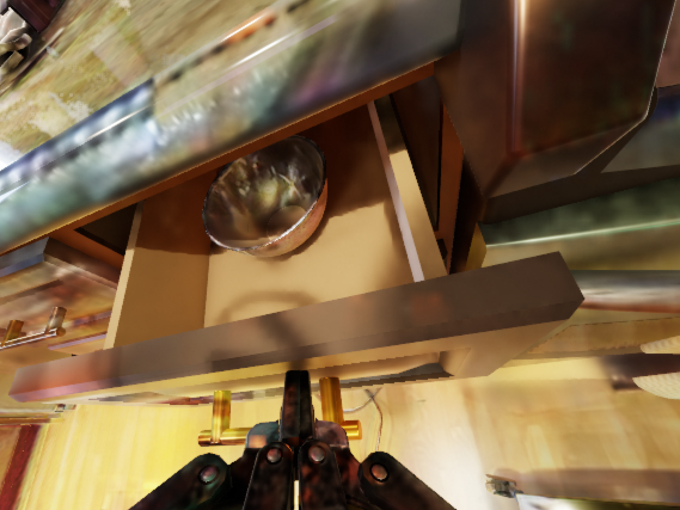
**Work out how much farther the spot at pixel 38,309 lies from the camera than the spot at pixel 359,369 does. Tell me briefly.**
4.4 inches.

**The spot at pixel 558,373 nearer to the lens than the metal bowl @ 263,222? Return a boolean.**
False

**quick check: the spot at pixel 65,434 or the spot at pixel 221,428 closer to cam? Answer in a sentence.**
The nearer one is the spot at pixel 221,428.

**Would you say the spot at pixel 653,477 is behind the spot at pixel 392,493, depth-wise, from the camera's view? Return a boolean.**
True

